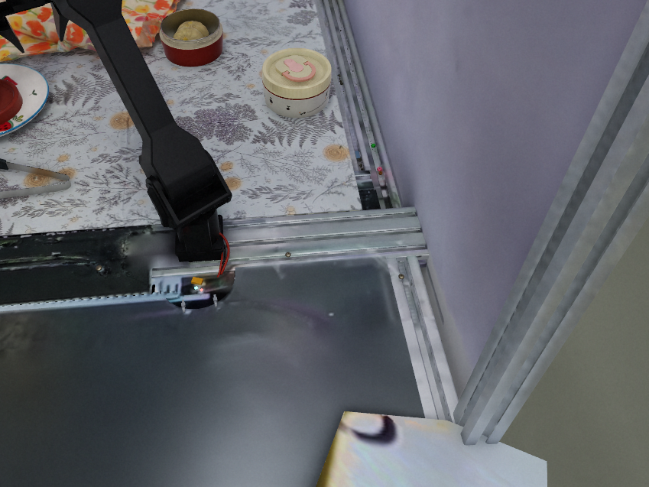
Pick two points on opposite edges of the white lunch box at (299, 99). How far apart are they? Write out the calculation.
Physical size ≈ 11.0 cm
Edge pixels: (264, 99), (328, 100)
Size in pixels = √((328 - 264)² + (100 - 99)²) = 64 px
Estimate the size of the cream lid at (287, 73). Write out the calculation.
Physical size ≈ 11.4 cm
Edge pixels: (262, 73), (330, 73)
Size in pixels = 330 - 262 = 68 px
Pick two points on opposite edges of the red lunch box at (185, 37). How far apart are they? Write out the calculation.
Physical size ≈ 11.7 cm
Edge pixels: (159, 37), (223, 37)
Size in pixels = 223 - 159 = 64 px
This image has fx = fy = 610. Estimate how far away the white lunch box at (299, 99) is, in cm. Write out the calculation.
Depth = focal length · physical size / size in pixels = 610 · 11.0 / 64 = 104.8 cm
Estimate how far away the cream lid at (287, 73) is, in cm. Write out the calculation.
Depth = focal length · physical size / size in pixels = 610 · 11.4 / 68 = 102.3 cm
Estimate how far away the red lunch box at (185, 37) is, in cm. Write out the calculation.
Depth = focal length · physical size / size in pixels = 610 · 11.7 / 64 = 111.5 cm
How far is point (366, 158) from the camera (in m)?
0.983
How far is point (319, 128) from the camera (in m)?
1.014
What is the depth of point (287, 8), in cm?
127.2
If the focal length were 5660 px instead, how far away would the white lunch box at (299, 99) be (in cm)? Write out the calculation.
Depth = focal length · physical size / size in pixels = 5660 · 11.0 / 64 = 972.8 cm
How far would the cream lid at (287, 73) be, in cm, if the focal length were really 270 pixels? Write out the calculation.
Depth = focal length · physical size / size in pixels = 270 · 11.4 / 68 = 45.3 cm
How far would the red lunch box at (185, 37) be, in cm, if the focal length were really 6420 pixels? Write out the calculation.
Depth = focal length · physical size / size in pixels = 6420 · 11.7 / 64 = 1173.7 cm
